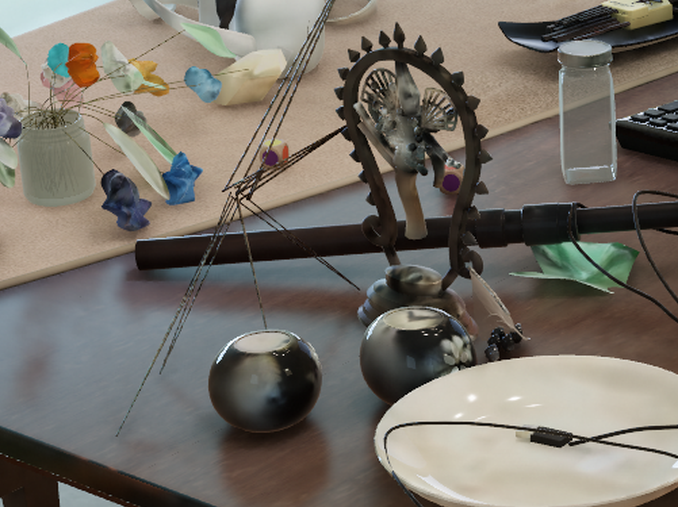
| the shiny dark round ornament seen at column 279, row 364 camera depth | 5.9 ft |
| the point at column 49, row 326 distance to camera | 6.6 ft |
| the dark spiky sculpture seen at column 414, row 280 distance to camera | 6.3 ft |
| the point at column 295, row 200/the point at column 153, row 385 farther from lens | The point at column 295, row 200 |
